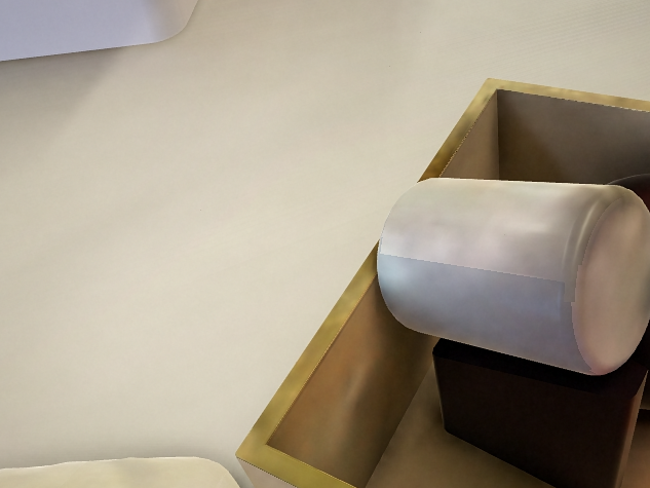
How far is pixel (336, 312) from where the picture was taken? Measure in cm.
14.4 cm
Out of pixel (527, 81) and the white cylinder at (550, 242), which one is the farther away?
pixel (527, 81)
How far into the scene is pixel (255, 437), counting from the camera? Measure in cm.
12.8 cm
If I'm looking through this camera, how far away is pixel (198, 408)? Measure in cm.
20.9 cm
